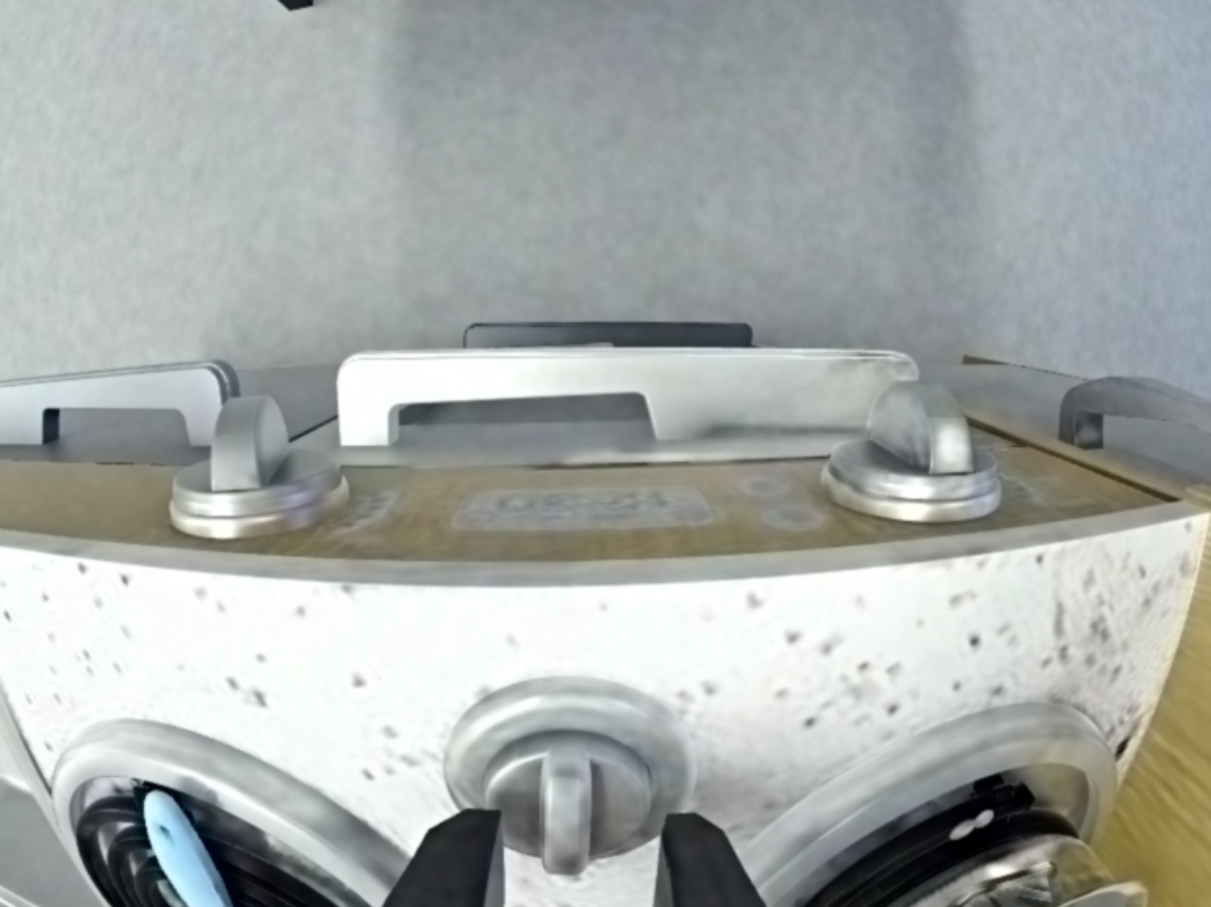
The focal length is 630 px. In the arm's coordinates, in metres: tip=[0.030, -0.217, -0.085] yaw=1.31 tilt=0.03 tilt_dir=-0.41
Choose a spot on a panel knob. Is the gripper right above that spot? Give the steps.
Panel knob: at (263, 473)
Going straight down, the gripper lands at: (580, 821)
Offset right in the image ≈ -0.081 m
Offset up in the image ≈ 0.061 m
Image right, in the arm's axes = (cos(yaw), sin(yaw)) = (cos(1.31), sin(1.31)) = (0.258, 0.966)
Image up, in the arm's axes = (-sin(yaw), cos(yaw)) = (-0.966, 0.258)
Move = offset right × image right + offset up × image up = -0.081 × (0.258, 0.966) + 0.061 × (-0.966, 0.258) = (-0.080, -0.063) m
Goal = tip + move = (0.030, -0.217) + (-0.080, -0.063) = (-0.050, -0.280) m
Distance to move = √((-0.080)² + (-0.063)²) = 0.102 m
Lined up (within 0.02 m)? 0.102 ≥ 0.02, so no
